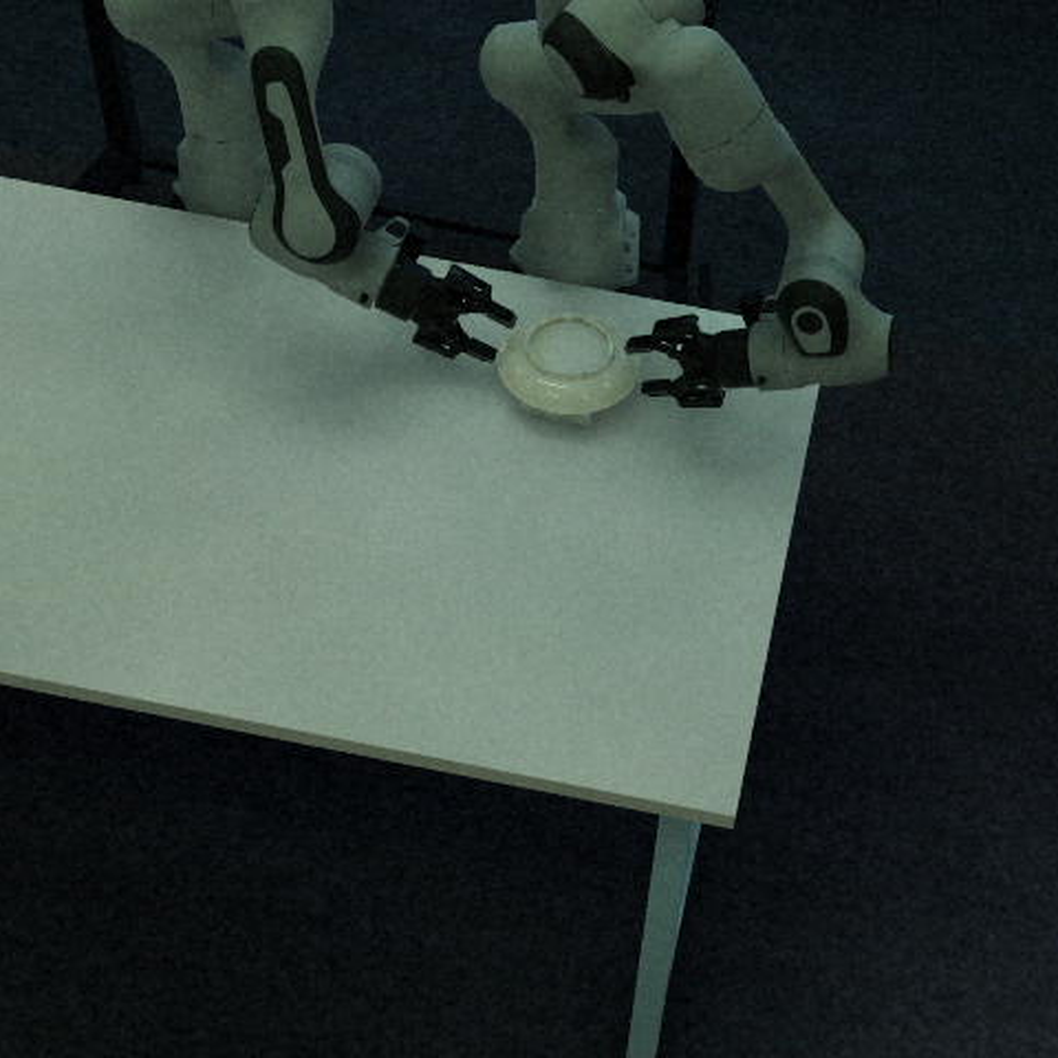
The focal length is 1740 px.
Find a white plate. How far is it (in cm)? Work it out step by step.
Position in the image: (591, 382)
Opposite edges: (498, 363), (639, 363)
Apparent span = 639 - 498 = 141 px
True span ≈ 18.0 cm
Distance from the camera = focal length · true span / apparent span = 1740 · 18.0 / 141 = 222.1 cm
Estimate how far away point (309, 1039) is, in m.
2.467
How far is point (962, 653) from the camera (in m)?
3.059
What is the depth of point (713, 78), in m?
1.866
